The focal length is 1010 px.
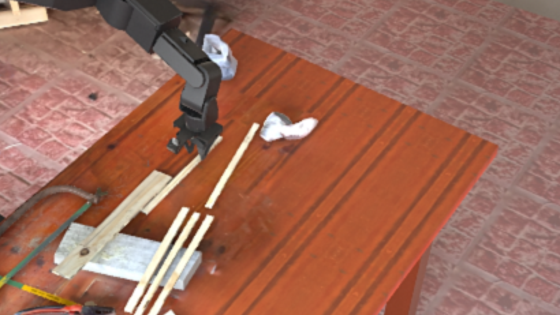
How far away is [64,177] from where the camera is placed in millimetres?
2344

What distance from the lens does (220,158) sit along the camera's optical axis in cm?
241.6

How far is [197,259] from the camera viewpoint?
2.15 meters

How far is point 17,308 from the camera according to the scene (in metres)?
2.07

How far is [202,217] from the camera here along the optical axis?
2279mm

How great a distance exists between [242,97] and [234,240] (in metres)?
0.48

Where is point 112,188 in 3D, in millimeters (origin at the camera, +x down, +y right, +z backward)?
(73, -387, -2325)

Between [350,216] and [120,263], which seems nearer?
[120,263]

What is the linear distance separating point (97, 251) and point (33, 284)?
15.0 centimetres

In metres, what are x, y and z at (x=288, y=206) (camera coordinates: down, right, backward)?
(0.112, 0.020, -2.319)

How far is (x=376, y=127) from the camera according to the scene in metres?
2.53

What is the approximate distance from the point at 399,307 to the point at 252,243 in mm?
768

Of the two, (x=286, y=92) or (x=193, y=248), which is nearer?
(x=193, y=248)

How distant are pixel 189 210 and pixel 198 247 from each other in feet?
0.29

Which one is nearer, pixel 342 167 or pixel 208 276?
pixel 208 276

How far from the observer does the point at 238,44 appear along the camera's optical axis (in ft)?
8.99

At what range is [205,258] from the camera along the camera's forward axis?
2.19m
